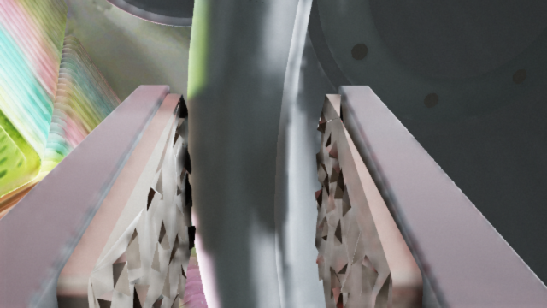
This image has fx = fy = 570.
| point (481, 9) depth | 26.9cm |
| point (444, 8) depth | 26.4cm |
| point (278, 266) depth | 8.4cm |
| point (344, 184) depth | 5.7cm |
| point (258, 46) depth | 6.5cm |
| point (44, 163) depth | 41.1cm |
